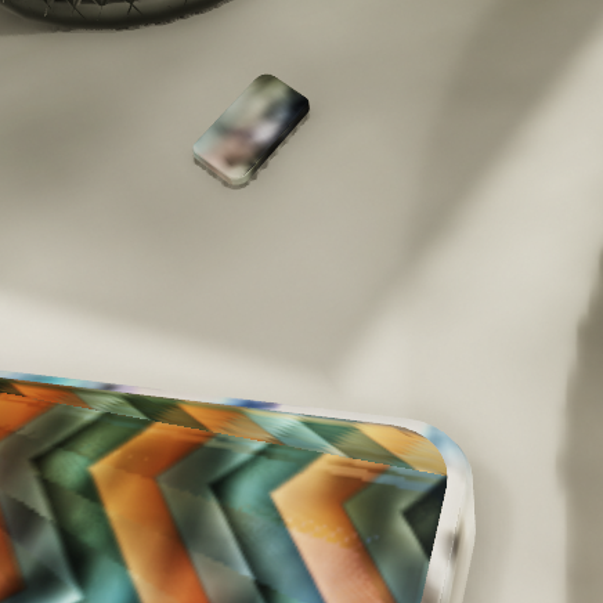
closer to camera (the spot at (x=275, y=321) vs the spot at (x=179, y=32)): spot at (x=275, y=321)
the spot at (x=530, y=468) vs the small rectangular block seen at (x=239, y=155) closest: spot at (x=530, y=468)
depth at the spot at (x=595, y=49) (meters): 0.23
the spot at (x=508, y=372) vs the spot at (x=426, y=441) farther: spot at (x=508, y=372)
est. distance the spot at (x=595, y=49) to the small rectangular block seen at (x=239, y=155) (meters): 0.06
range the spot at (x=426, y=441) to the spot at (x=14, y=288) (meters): 0.08
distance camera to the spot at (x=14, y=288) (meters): 0.20
